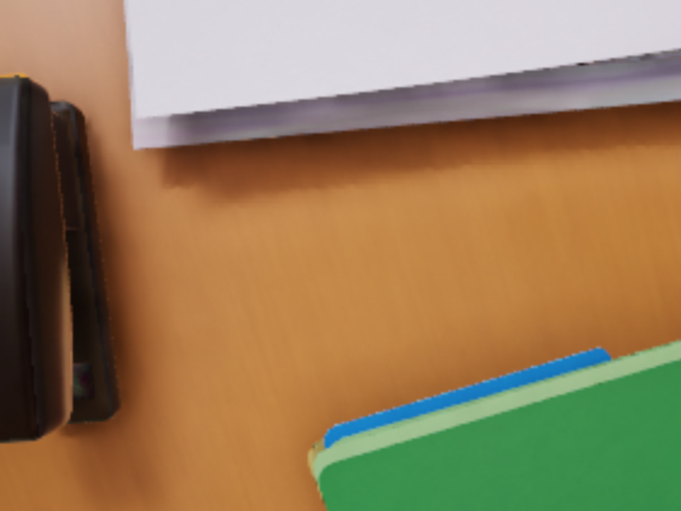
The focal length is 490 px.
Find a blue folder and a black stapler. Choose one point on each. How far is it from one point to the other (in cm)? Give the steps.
Blue folder: at (408, 410), depth ≈ 16.6 cm
Black stapler: at (8, 347), depth ≈ 14.7 cm
Difference in the image plane ≈ 12.5 cm
Depth difference = 16.6 − 14.7 = 1.9 cm
Distance = √(difference in the image plane² + depth difference²) = √(12.5² + 1.9²) = 12.6 cm
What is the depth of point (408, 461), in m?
0.166
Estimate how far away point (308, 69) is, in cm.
16.3
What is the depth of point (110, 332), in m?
0.196
